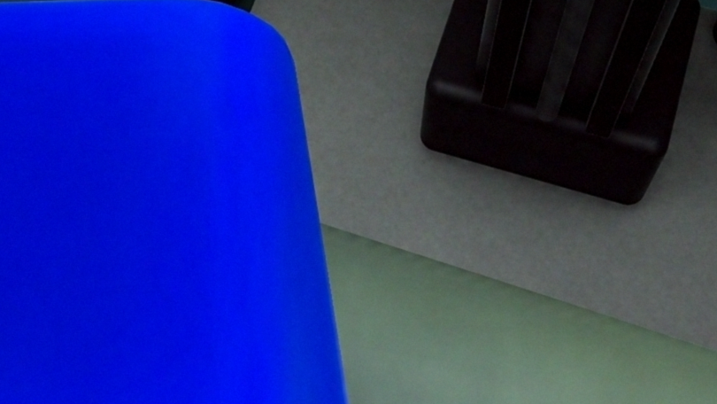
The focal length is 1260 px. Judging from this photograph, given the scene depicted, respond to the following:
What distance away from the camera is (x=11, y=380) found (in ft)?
0.207

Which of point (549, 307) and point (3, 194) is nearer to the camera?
point (3, 194)

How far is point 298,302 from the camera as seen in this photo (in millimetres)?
68

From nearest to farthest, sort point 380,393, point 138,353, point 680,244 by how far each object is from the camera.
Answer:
point 138,353
point 380,393
point 680,244

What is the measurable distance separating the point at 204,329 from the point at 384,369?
161mm

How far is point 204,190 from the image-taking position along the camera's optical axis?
0.068 meters

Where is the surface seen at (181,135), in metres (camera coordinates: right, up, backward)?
(-0.010, 0.004, -0.070)

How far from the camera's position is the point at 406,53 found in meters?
0.914

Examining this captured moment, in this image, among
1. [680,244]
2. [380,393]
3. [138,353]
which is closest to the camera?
[138,353]

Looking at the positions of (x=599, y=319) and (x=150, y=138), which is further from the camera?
(x=599, y=319)

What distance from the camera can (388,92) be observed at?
901mm

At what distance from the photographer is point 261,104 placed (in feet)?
0.239

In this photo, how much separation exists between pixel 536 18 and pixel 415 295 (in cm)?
51.8

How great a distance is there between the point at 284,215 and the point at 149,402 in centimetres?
1.3

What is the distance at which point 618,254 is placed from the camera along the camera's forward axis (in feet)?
2.791

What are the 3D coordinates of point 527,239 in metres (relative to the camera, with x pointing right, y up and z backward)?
(0.114, -0.026, -0.855)

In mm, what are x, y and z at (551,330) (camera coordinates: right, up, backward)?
(35, -23, -227)

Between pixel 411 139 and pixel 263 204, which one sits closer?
pixel 263 204

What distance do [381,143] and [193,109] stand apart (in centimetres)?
81.4

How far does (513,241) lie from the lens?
0.854 metres

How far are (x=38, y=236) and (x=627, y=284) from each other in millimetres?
801

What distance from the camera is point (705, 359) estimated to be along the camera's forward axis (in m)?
0.225
